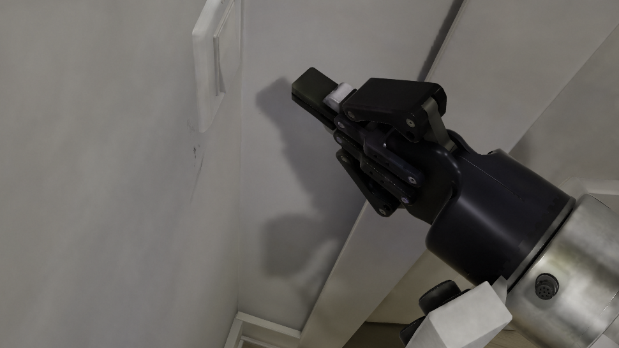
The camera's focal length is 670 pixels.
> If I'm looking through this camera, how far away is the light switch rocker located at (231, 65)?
The light switch rocker located at (231, 65) lies at roughly 44.7 cm from the camera.
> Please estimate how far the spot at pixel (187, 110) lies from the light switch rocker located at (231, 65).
The light switch rocker located at (231, 65) lies at a distance from the spot at pixel (187, 110) of about 5.2 cm.
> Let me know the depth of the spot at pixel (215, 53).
From where the picture was taken, the spot at pixel (215, 53) is about 41.0 cm away.
